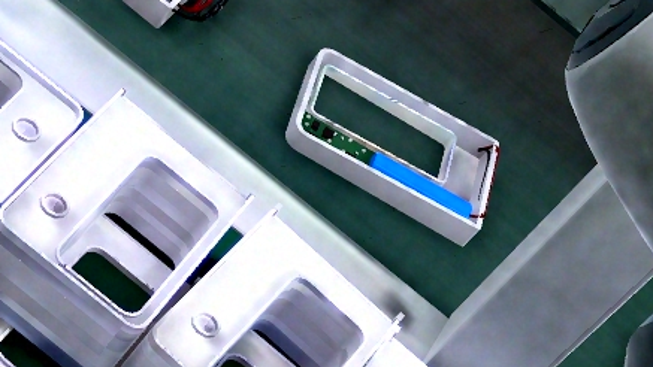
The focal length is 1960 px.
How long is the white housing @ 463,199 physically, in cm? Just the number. 10.0
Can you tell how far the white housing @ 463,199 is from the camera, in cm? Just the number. 91.0
